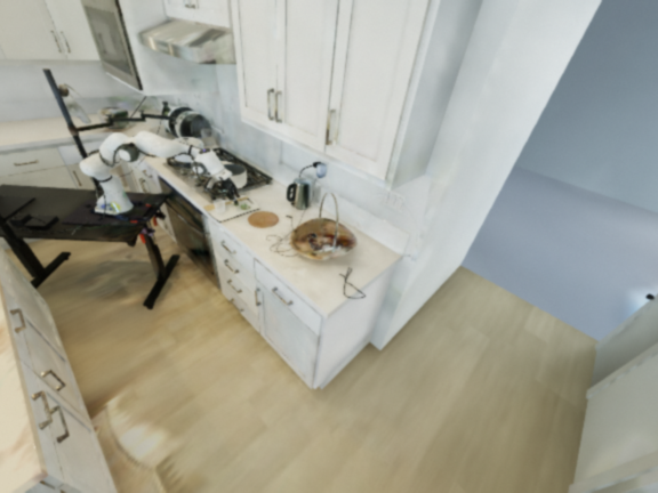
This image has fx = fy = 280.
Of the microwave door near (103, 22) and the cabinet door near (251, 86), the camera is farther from the microwave door.
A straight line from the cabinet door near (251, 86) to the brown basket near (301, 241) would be 2.9 ft long.
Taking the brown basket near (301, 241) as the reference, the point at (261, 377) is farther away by 1.1 ft.
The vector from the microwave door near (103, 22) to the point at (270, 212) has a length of 5.6 ft.
